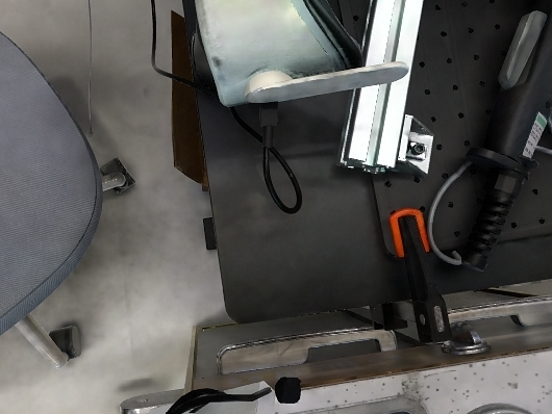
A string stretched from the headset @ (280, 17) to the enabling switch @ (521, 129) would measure 235 mm.
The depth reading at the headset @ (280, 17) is 304 mm.
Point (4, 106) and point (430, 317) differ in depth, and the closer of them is point (430, 317).
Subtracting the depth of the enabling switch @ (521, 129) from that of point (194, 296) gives 688 mm.
